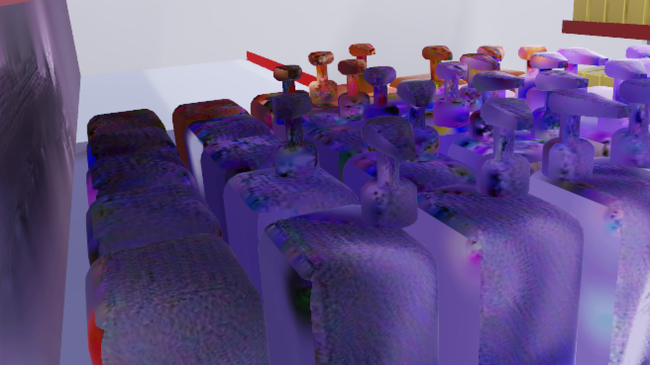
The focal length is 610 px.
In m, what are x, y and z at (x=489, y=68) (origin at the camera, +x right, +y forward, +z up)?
(0.119, 0.442, 0.082)

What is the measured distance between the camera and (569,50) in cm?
46.1

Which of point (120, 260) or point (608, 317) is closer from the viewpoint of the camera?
point (120, 260)

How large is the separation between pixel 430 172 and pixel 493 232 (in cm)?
8.7

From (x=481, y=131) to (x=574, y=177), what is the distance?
8.8 cm

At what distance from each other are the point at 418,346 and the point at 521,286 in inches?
2.08

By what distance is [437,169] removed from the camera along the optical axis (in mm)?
346

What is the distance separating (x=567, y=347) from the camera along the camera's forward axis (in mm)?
287

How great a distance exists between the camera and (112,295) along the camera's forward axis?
0.754 feet

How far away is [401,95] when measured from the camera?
354mm

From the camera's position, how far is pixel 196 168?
474mm

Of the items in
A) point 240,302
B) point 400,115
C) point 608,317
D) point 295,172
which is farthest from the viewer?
point 400,115

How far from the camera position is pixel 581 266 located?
0.28 meters

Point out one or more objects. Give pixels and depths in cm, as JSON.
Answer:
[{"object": "orange bottle", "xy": [323, 86], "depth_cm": 54.5}]

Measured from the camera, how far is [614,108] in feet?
0.91

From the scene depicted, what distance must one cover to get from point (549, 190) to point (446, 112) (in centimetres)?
12.9

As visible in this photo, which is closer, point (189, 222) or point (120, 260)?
point (120, 260)

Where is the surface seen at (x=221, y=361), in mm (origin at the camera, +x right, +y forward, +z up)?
(-38, 226, -66)
